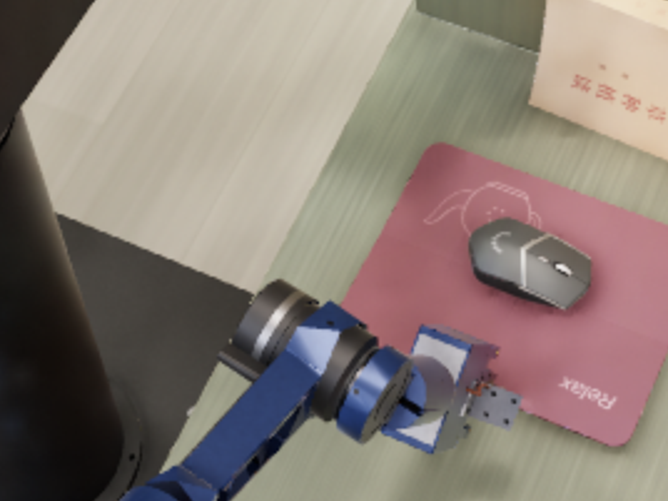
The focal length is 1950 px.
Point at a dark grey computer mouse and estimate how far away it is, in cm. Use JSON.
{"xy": [519, 245], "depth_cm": 160.1}
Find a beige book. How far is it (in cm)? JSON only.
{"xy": [611, 63], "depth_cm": 166.0}
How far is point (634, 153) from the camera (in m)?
1.69
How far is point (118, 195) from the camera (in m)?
2.55
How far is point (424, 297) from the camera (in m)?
1.61
